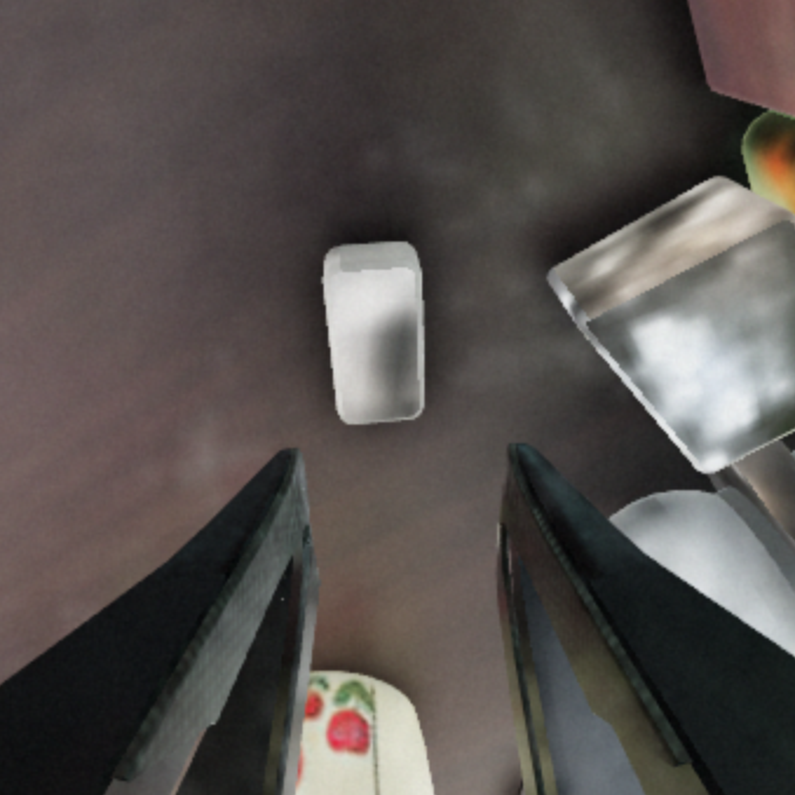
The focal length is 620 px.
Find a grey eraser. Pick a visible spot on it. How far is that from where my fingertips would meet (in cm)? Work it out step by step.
Where the fingertips would meet: at (400, 483), depth ≈ 10.0 cm
Grey eraser: at (371, 329), depth ≈ 13.8 cm
Ahead = object depth − fingertip depth = 13.8 − 10.0 = 3.8 cm
Right of the fingertips ≈ -0.7 cm
Down from the fingertips ≈ -2.6 cm
Straight-line distance = √(ahead² + right² + down²) = √(3.8² + (-0.7)² + (-2.6)²) = 4.7 cm
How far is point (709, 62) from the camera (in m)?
0.124
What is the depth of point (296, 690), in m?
0.082
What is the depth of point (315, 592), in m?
0.095
